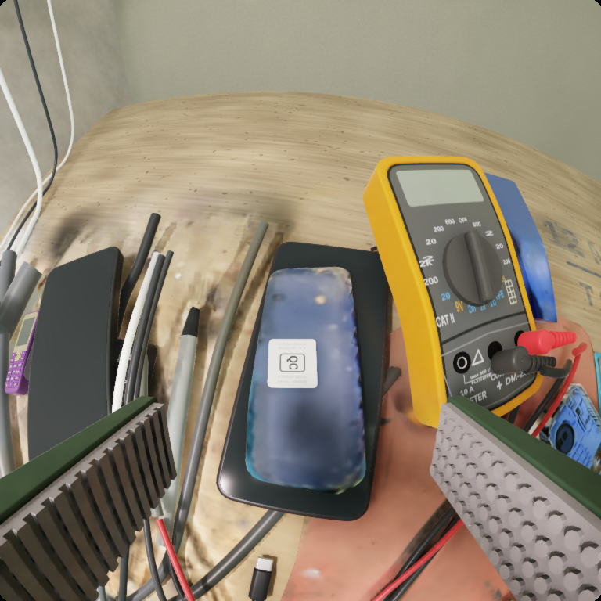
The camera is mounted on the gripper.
The charging cable plug at column 264, row 565 — how much sideways and how much up or down to line up? Give it in cm.
Left 2 cm, down 10 cm
For the dark blue device casing at column 312, row 446, give the up-or-down offset from the gripper's boresight in the wrist image. Give it in cm.
Down 3 cm
Distance between end-effector fingertips and the yellow digital multimeter at column 420, row 212? Give it in cm.
12 cm
